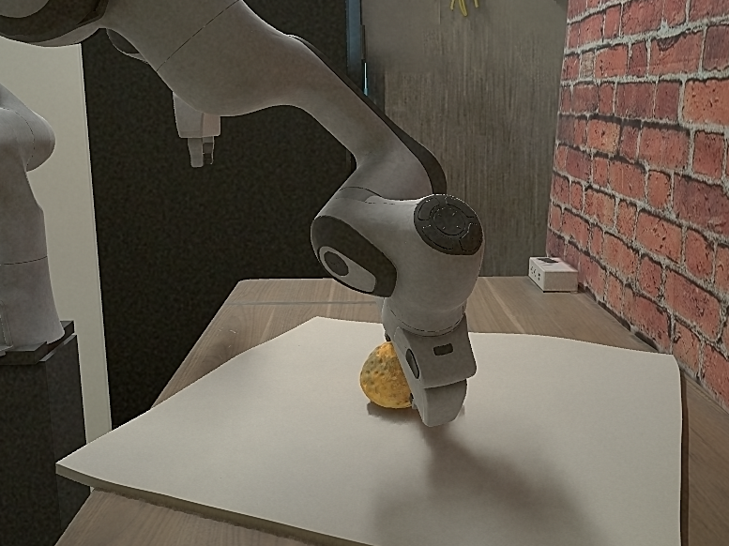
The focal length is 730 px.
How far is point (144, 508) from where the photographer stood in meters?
0.738

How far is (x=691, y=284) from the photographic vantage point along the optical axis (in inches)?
41.45

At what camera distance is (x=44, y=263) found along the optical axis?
1205 mm

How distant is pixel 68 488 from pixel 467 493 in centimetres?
82.3

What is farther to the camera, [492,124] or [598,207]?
[492,124]

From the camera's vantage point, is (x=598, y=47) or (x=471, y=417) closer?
(x=471, y=417)

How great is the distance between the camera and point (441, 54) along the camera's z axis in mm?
2664

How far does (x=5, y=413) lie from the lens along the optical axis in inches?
46.88

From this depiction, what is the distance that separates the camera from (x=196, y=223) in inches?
108.05

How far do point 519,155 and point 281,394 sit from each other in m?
2.001

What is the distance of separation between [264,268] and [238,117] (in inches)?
22.72

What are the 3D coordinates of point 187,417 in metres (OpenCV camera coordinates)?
(-0.223, 0.181, 0.923)

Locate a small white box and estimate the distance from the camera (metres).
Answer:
(552, 271), 1.546 metres

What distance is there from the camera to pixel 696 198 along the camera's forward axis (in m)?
1.031

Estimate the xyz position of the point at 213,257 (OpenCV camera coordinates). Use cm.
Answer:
(-57.6, -5.9, 278.0)

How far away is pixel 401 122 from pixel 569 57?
1.085m

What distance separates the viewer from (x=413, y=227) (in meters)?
0.697

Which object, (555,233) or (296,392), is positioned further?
(555,233)
